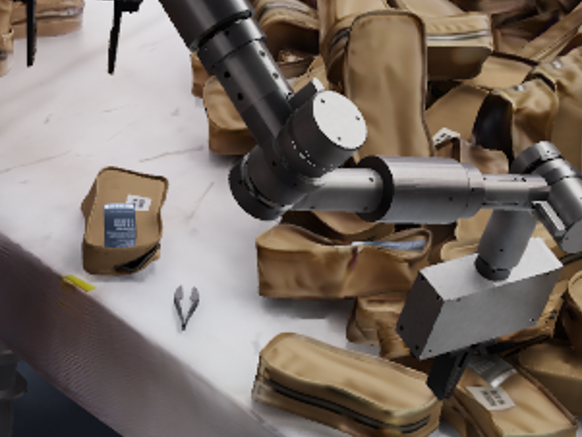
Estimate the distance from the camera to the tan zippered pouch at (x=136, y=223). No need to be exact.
14 feet.
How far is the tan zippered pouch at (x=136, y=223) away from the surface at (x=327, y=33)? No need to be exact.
1 foot.
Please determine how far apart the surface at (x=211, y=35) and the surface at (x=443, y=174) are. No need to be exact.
1 foot.
